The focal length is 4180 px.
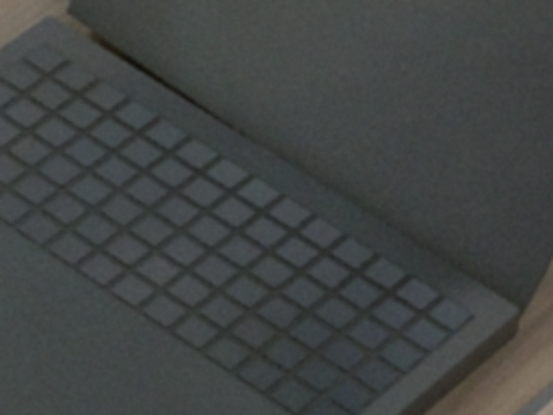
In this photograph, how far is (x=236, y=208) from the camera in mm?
2022

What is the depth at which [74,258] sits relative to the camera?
199.4 cm

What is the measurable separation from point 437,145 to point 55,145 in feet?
0.616

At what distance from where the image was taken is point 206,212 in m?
2.020

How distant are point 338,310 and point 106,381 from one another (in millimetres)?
118

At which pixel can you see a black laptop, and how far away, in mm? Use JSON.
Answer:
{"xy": [178, 314], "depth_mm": 1973}

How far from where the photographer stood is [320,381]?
6.393ft

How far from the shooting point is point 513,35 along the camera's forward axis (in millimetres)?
1998

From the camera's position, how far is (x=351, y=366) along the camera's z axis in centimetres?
195.6

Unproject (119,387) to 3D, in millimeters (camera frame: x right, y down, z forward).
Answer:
(-72, 83, 1941)

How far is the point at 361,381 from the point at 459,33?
0.597 feet

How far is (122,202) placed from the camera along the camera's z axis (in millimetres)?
2021

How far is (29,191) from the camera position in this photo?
202.2 cm

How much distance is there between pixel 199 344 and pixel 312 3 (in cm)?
19.4

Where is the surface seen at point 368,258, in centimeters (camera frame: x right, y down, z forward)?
(4.4, 2.4, 200.4)
